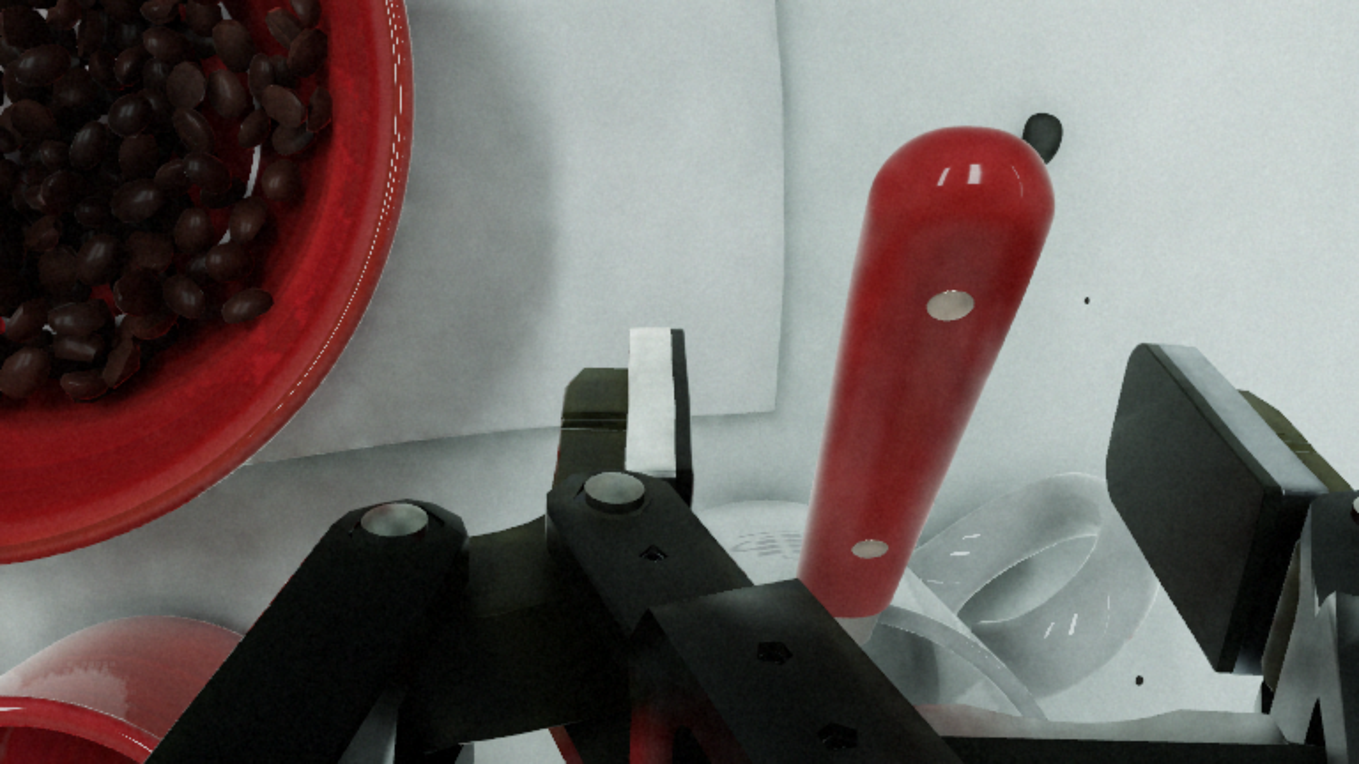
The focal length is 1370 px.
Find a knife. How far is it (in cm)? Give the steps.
Pixel: (908, 402)
Endpoints: (837, 349), (976, 405)
Span in pixels = √((976 - 837)² + (405 - 349)²) = 150 px
Physical span ≈ 1.7 cm
Distance from the camera = focal length · physical span / span in pixels = 1370 · 1.7 / 150 = 15.5 cm
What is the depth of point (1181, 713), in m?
0.099
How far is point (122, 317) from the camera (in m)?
0.288
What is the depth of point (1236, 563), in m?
0.135
